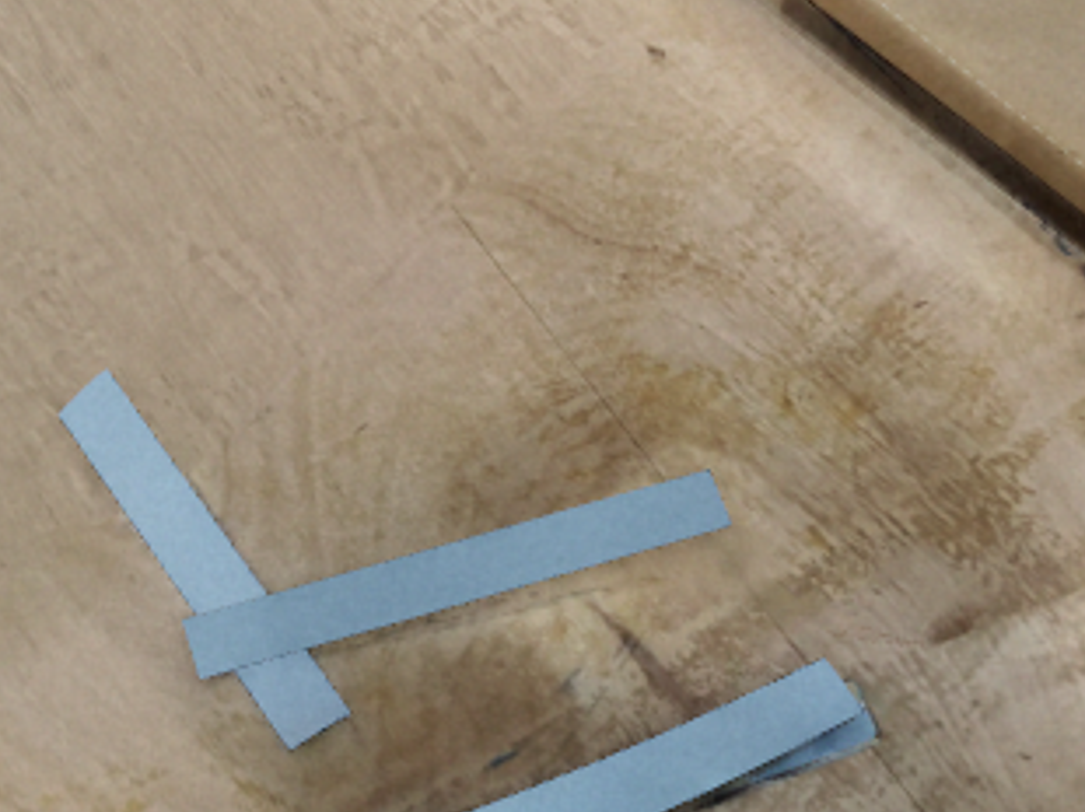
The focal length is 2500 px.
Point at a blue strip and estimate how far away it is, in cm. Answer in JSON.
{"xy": [110, 446], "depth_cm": 131.6}
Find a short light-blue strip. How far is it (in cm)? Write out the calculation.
Position in the image: (540, 551)
Edges: (189, 650), (720, 498)
Apparent size = sqrt((720 - 189)**2 + (650 - 498)**2) = 552 px
Real size ~ 28.5 cm
Distance from the camera = focal length * real size / apparent size = 2500 * 28.5 / 552 = 129.1 cm
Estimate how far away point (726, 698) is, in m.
1.25
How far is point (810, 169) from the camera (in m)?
1.41
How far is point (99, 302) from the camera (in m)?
1.36
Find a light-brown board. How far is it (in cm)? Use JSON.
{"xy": [1016, 12], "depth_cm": 137.4}
